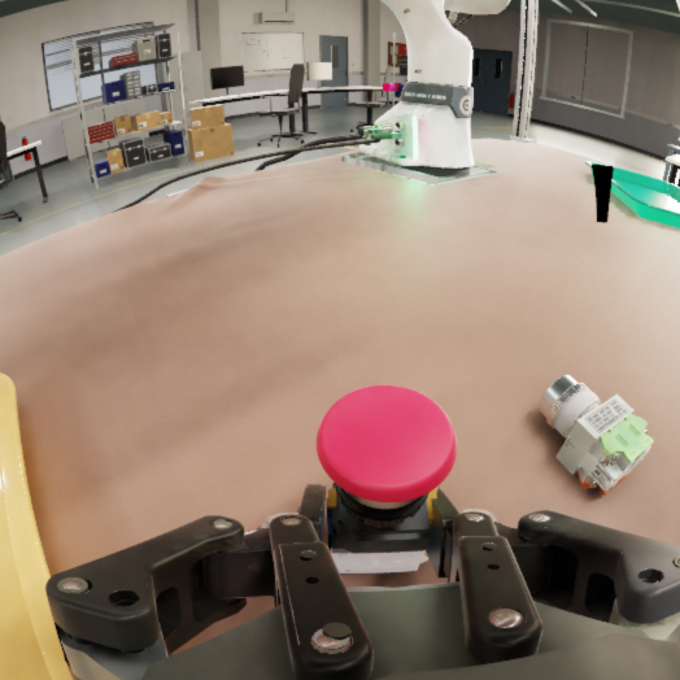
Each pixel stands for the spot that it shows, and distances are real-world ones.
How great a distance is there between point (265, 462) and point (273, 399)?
0.04 m

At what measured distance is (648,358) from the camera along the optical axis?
0.24 m

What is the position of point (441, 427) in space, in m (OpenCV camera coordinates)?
(0.028, 0.024, 0.104)

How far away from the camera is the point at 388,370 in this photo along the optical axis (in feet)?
0.78

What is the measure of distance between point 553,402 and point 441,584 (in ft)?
0.47

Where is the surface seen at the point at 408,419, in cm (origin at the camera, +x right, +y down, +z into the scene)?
(1.8, 2.2, 10.5)

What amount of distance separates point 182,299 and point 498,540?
0.30 metres

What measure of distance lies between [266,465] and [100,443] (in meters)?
0.10

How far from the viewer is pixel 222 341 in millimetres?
263

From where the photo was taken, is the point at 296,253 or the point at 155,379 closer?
the point at 155,379

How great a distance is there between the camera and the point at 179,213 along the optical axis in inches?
19.13

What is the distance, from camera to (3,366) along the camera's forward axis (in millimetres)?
240

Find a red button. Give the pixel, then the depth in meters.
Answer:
[380,515], 0.106 meters

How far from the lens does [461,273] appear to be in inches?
13.23

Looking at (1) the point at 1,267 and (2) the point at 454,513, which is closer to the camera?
(2) the point at 454,513

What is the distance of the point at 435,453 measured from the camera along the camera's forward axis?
98 millimetres

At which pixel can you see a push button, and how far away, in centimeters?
(595, 440), 15.3 centimeters

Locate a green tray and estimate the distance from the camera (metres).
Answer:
(671, 203), 0.613 metres

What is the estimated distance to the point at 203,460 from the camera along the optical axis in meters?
0.19

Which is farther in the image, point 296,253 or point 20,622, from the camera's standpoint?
point 296,253
